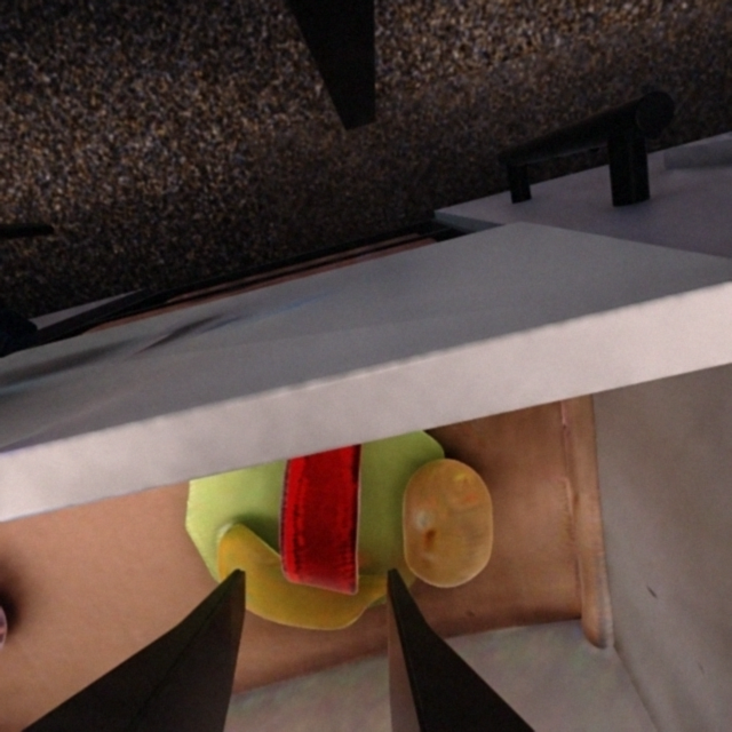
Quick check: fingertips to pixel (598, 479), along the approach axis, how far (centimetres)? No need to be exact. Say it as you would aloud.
Three centimetres
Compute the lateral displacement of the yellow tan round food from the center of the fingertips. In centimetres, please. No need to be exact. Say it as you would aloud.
Right four centimetres
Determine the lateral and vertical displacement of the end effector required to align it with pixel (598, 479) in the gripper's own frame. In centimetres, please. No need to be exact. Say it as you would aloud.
Right nine centimetres, up two centimetres
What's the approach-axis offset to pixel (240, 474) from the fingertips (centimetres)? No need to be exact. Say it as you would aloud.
Four centimetres
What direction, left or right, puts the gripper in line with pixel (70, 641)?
Left
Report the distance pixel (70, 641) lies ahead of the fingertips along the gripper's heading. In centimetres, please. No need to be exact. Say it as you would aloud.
Seven centimetres
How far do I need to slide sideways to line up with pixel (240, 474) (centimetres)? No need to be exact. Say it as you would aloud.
Left three centimetres
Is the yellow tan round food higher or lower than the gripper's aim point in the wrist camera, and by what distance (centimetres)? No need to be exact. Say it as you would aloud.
Up two centimetres
